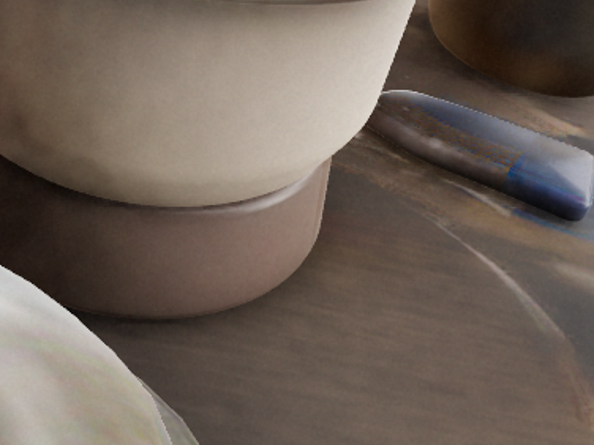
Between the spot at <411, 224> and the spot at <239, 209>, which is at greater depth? The spot at <411, 224>.
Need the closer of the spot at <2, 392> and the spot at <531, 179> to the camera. The spot at <2, 392>.
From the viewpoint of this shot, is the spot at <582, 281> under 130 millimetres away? No.
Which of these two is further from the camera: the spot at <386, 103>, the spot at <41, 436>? The spot at <386, 103>.
